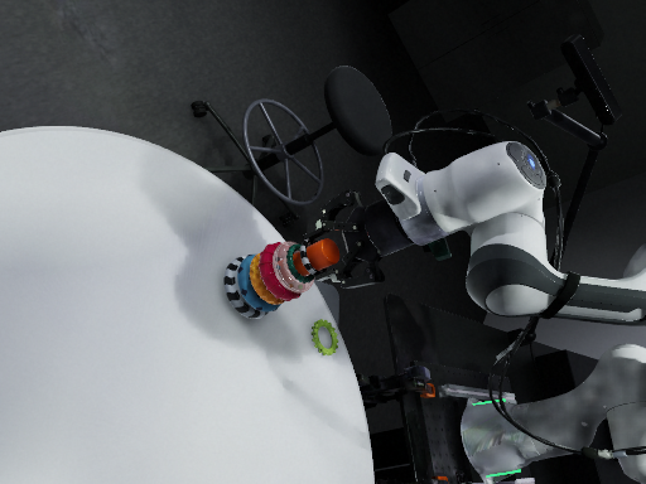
> The high stool at (346, 102) closer than 130cm to the lens?
no
> Which of the lime green ring at (329, 349) and the translucent pink ring at (280, 272) is at the greater distance from the camera?
the lime green ring
> What distance separates the orange ring at (266, 296) from the camera?
103.6cm
